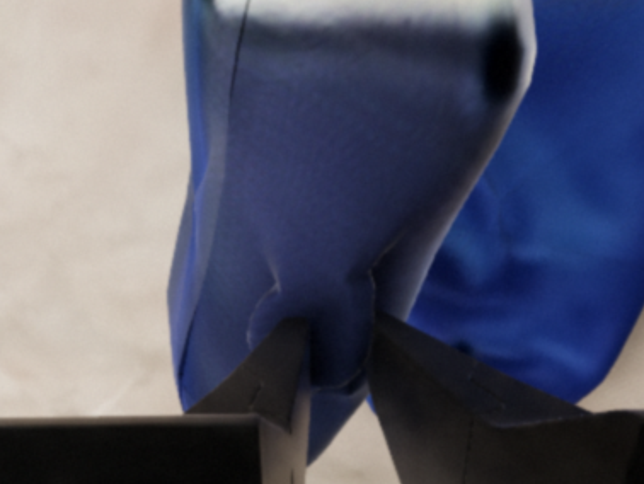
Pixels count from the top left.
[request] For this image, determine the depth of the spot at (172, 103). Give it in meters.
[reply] 0.28
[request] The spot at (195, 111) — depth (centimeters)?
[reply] 11
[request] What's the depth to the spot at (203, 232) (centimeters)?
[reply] 12
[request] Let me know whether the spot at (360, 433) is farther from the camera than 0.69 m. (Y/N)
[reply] N
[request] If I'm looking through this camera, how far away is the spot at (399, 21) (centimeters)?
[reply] 8
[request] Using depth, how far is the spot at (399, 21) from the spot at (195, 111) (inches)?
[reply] 2
